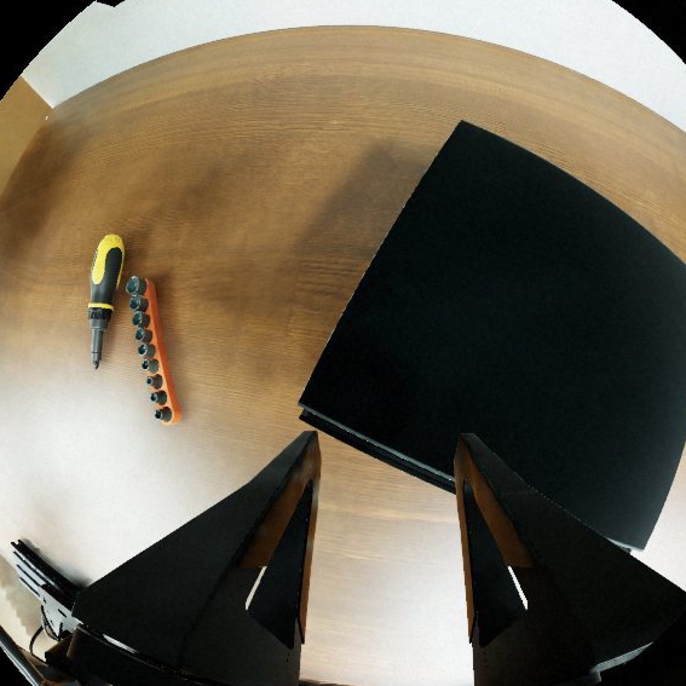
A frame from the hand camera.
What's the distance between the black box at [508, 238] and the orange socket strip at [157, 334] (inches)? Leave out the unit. 9.7
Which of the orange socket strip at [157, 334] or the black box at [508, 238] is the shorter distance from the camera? black box
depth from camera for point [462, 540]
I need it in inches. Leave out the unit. 3.1
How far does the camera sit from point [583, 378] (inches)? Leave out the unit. 4.7
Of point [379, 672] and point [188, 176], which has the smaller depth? point [379, 672]
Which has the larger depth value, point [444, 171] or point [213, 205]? point [213, 205]
